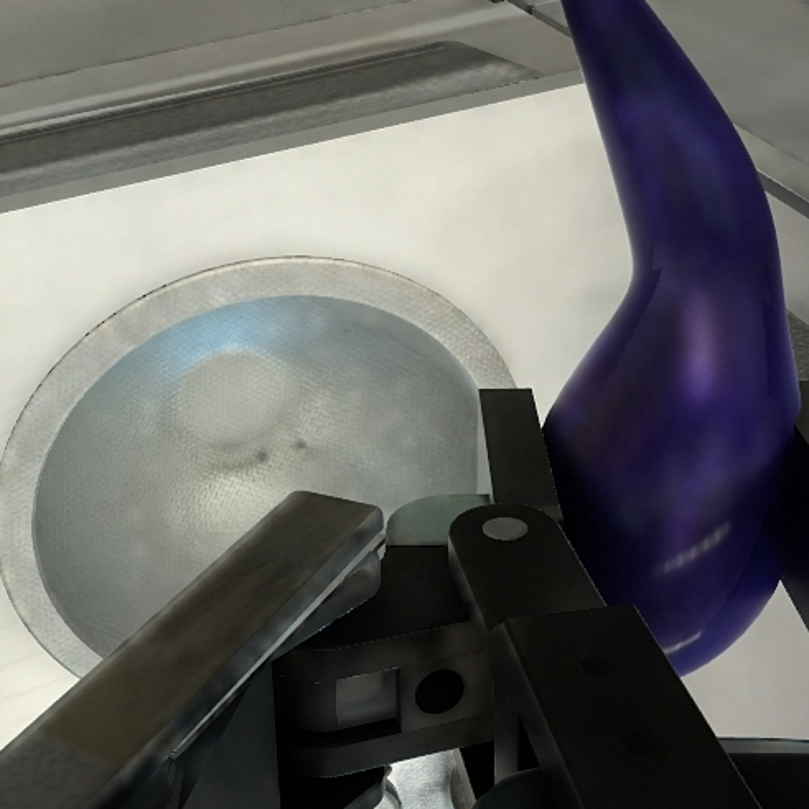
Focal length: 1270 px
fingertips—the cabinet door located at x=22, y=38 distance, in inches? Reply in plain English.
Distance from the fingertips to the cabinet door located at x=22, y=38: 15.0 inches.
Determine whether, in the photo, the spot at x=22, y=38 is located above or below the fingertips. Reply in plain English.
The spot at x=22, y=38 appears above the fingertips in the photo.
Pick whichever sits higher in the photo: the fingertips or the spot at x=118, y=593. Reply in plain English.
The fingertips are higher in the photo.
